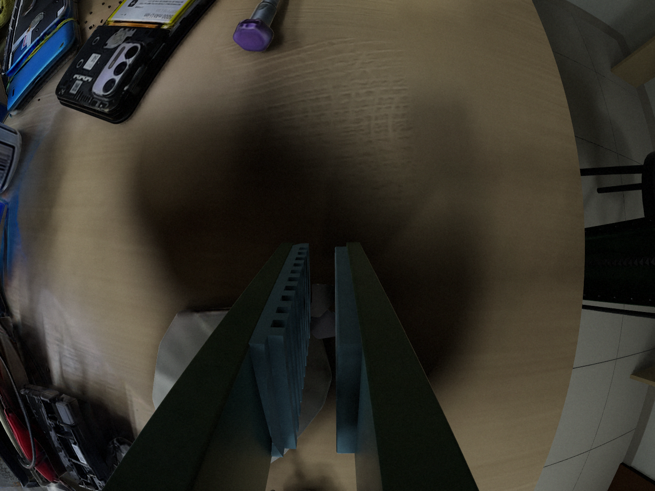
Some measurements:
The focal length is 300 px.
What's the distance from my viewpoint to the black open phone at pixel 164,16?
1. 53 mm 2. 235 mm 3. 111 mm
3
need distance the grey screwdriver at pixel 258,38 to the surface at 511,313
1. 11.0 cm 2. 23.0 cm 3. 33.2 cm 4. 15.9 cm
4
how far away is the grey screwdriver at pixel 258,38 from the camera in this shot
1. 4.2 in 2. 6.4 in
1
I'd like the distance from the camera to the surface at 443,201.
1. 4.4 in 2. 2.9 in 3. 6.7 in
1
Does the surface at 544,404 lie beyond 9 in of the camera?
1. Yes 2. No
2
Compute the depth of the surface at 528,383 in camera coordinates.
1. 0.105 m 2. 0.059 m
1
